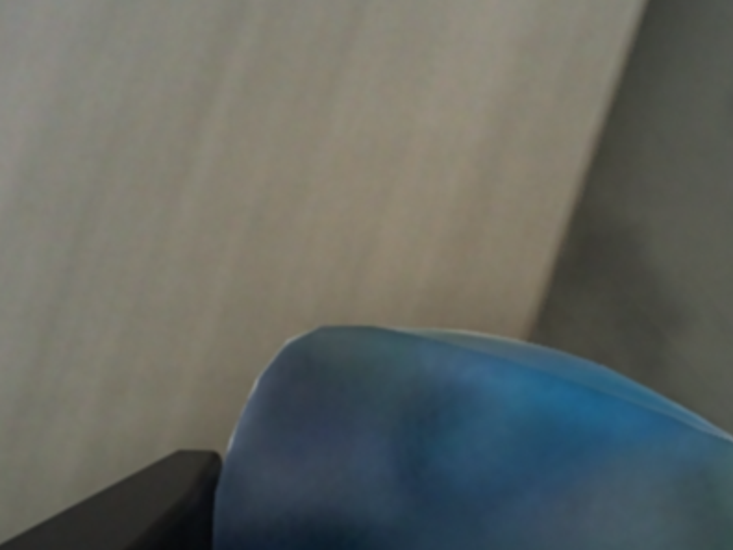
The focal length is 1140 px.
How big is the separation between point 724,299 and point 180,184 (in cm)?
8.8

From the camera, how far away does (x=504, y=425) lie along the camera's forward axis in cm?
10.1

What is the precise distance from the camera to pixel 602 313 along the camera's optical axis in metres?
0.182

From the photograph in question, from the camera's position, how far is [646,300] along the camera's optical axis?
18.2cm

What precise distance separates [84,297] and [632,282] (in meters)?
0.085

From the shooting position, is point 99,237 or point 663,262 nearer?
point 99,237

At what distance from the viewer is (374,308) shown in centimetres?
15.6

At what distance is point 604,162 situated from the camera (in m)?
0.184

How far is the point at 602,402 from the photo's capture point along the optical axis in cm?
10.2

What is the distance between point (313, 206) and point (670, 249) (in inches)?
2.44

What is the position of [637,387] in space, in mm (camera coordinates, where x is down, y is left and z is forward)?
(11, -26, 107)

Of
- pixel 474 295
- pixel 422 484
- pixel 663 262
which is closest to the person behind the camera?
pixel 422 484

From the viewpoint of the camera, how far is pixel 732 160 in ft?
0.601

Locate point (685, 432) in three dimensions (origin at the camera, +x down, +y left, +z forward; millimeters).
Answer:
(14, -29, 102)

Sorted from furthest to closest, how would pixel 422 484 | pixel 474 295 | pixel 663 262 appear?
pixel 663 262
pixel 474 295
pixel 422 484

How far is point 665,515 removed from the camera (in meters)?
0.100

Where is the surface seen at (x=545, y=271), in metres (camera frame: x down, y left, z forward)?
(-0.001, -0.024, 0.156)

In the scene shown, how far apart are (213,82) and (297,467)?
0.239ft

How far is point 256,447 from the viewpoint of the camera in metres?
0.103

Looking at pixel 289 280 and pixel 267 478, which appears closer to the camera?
pixel 267 478

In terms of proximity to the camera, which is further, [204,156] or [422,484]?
[204,156]
